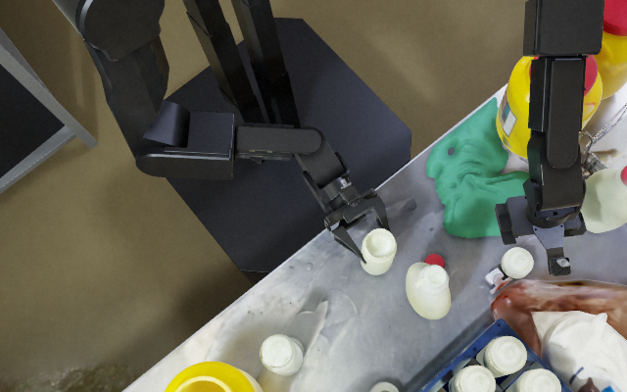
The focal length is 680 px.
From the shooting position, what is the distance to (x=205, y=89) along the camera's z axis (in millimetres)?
1956

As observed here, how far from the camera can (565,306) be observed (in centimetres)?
119.4

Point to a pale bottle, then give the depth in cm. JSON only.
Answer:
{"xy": [376, 239], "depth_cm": 113.4}

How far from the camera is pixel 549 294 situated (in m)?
1.208

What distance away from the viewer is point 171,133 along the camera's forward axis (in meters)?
1.152

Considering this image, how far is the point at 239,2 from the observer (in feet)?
4.248

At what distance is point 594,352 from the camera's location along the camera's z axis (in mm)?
1092

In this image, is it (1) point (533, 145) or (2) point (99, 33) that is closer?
(2) point (99, 33)

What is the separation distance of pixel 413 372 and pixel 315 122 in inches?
35.01

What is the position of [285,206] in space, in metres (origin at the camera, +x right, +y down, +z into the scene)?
(-0.076, 0.028, 1.831)

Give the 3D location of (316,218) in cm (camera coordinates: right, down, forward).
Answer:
(0.9, 5.9, 181.4)

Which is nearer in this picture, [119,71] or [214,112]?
[119,71]

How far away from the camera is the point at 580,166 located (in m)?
0.945

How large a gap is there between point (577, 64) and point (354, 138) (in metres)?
0.997

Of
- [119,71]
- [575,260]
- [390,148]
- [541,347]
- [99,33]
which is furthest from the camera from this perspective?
[390,148]

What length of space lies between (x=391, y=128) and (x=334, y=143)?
163mm

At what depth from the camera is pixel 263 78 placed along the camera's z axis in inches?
62.34

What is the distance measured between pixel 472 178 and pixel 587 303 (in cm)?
29.7
